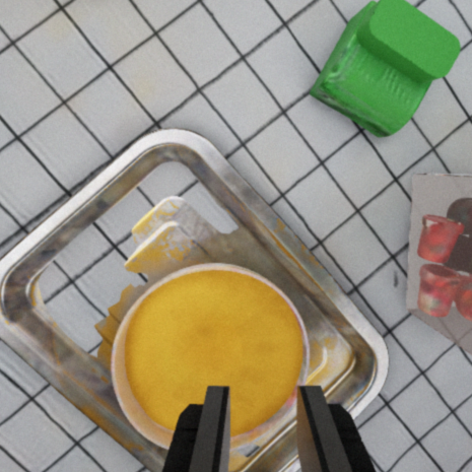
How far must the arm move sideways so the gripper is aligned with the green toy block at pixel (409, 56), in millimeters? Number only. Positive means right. 92
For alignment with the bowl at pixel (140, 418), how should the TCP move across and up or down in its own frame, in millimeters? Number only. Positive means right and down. [-69, 74]
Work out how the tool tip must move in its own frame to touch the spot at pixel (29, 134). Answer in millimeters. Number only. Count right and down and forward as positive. [-149, -96, 150]
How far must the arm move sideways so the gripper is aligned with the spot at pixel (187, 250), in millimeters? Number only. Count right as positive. -48
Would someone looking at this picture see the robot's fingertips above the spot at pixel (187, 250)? no
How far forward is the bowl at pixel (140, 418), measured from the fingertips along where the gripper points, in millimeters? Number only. 109
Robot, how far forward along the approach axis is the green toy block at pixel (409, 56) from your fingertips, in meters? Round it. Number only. 0.13
